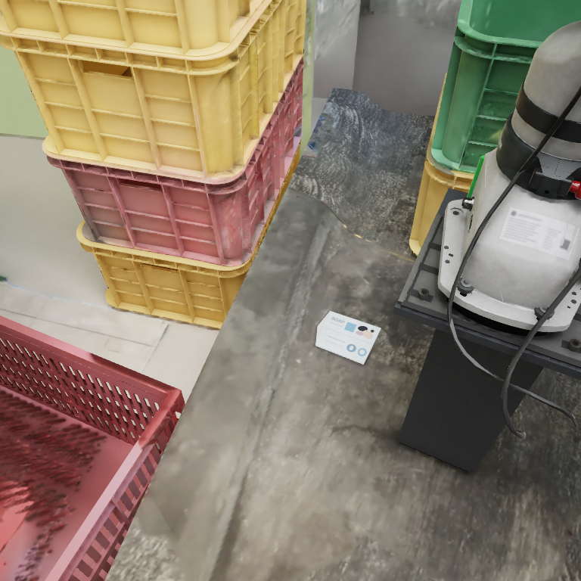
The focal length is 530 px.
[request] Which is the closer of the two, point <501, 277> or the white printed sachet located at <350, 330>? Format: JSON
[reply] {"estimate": "point <501, 277>"}
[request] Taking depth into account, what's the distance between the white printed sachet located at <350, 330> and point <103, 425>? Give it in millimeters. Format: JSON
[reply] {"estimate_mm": 633}
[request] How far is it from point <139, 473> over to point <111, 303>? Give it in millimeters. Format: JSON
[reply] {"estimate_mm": 691}
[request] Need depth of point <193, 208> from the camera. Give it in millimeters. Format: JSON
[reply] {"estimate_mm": 1134}
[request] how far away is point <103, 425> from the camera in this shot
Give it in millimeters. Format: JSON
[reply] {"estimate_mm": 1244}
